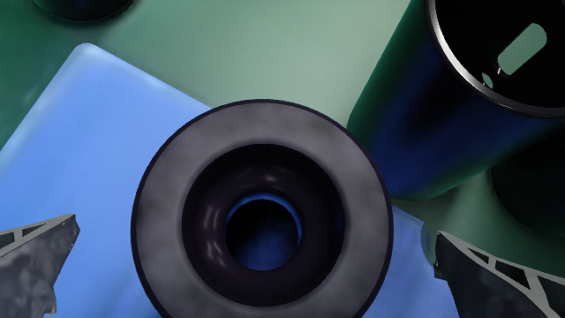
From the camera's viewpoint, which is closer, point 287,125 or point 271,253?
point 287,125

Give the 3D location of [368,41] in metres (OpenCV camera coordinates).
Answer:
(0.037, -0.051, 0.244)

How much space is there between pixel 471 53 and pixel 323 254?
4.52 inches

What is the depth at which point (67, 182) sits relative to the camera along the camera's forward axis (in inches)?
8.70

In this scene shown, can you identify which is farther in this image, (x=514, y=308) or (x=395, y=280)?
(x=395, y=280)

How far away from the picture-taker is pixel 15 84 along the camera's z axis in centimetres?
23.1

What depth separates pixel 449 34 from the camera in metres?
0.19

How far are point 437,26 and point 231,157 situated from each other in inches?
2.10

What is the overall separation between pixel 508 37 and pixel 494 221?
0.269 ft

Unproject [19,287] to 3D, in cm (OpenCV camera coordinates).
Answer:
(-4.3, 2.1, 9.3)

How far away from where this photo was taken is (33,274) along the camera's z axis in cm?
9.8

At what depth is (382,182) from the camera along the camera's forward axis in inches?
4.41

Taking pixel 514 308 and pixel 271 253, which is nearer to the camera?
pixel 514 308

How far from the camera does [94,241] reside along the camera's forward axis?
0.22 metres

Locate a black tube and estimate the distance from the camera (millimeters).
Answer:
[246,139], 112 millimeters

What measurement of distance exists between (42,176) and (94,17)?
69 millimetres

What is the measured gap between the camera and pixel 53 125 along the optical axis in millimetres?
226

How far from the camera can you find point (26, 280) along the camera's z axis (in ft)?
0.31
